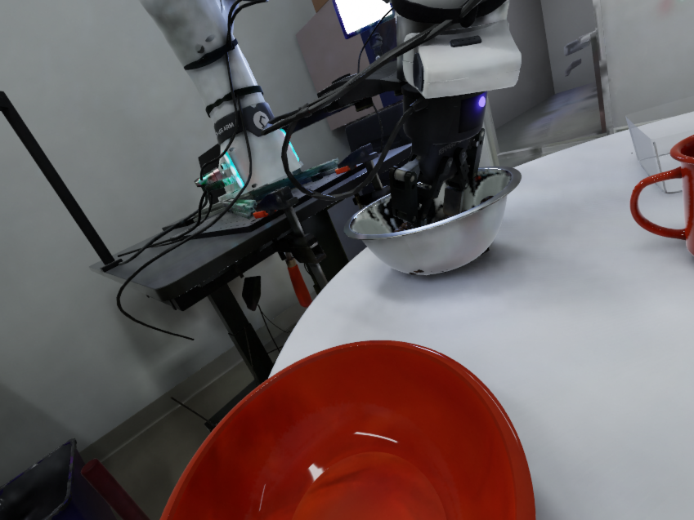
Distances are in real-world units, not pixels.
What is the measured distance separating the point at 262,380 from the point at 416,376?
1.389 meters

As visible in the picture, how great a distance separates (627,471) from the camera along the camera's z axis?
0.523 ft

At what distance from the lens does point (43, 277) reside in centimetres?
126.1

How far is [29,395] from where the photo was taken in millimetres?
1272

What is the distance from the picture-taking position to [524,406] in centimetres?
20.3

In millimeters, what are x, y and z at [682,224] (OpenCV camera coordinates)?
(292, -31, 306)

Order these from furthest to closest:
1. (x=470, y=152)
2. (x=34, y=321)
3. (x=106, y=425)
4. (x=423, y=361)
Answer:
(x=106, y=425) → (x=34, y=321) → (x=470, y=152) → (x=423, y=361)

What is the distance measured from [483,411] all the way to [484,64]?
0.212 metres

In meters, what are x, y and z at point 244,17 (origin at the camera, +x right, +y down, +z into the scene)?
(-0.533, -1.257, 1.633)

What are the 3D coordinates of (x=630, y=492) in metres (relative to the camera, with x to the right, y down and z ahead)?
(0.122, 0.100, 0.152)

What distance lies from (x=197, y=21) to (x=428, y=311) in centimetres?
56.5

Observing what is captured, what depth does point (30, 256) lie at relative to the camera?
123.1 centimetres

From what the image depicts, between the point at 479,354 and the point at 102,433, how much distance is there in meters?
1.836

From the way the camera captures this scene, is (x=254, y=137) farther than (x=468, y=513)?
Yes

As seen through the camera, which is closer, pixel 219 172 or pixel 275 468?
pixel 275 468

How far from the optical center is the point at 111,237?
54.51 inches

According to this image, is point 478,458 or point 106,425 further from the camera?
point 106,425

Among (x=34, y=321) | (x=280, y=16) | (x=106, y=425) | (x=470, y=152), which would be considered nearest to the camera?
(x=470, y=152)

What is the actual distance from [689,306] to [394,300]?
21.7 centimetres

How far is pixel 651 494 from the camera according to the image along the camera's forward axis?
5.90 inches

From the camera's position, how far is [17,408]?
4.113 feet

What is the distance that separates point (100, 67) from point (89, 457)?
1.706 metres

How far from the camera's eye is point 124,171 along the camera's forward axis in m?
1.389
